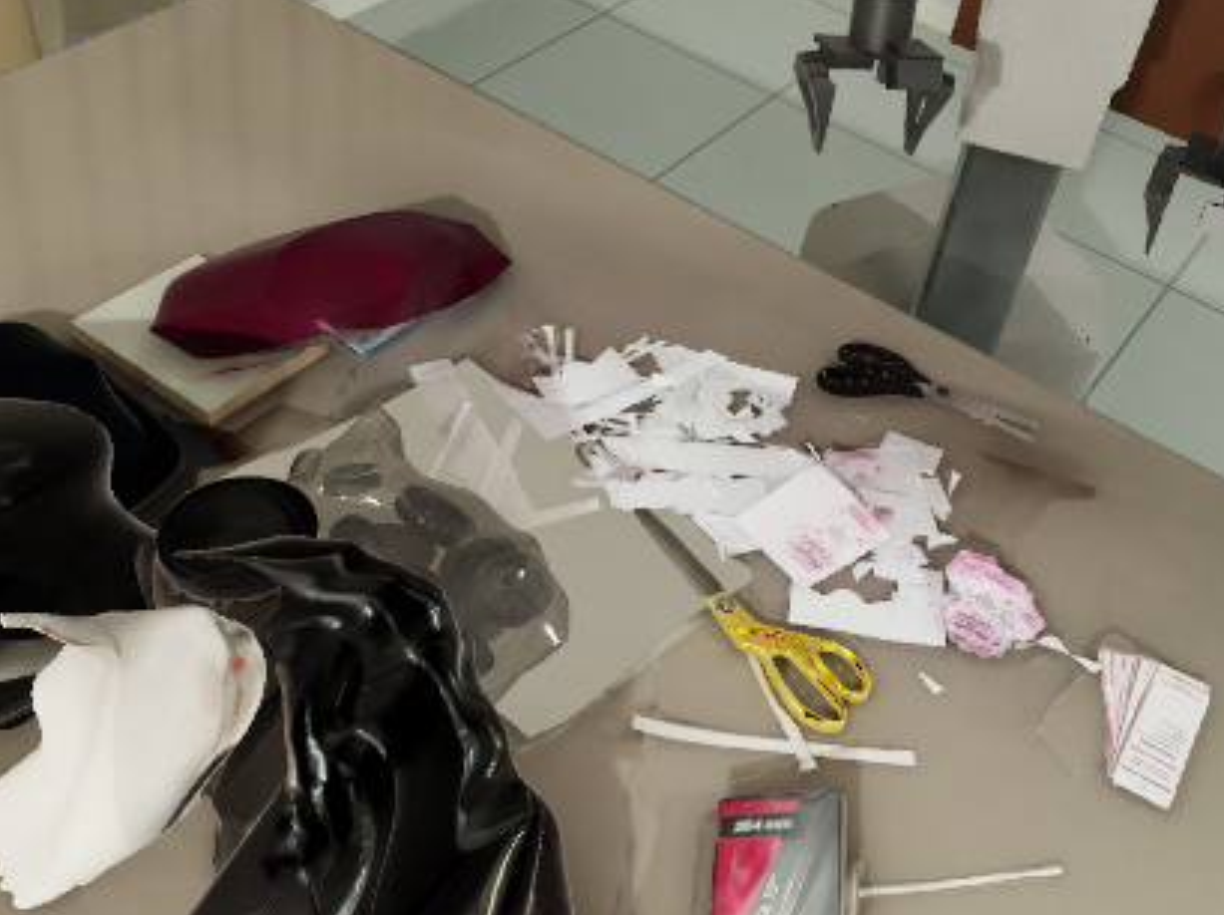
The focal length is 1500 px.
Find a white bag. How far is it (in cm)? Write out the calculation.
Pixel: (127, 716)
Opposite edges: (80, 884), (142, 610)
Size in pixels = √((142 - 80)² + (884 - 610)²) = 281 px
Actual size ≈ 15.6 cm
Depth = focal length × actual size / size in pixels = 1500 × 15.6 / 281 = 83.3 cm
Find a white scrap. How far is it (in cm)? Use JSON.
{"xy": [588, 378], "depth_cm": 132.2}
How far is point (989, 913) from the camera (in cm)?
99.7
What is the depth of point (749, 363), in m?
1.380
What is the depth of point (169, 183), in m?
1.442
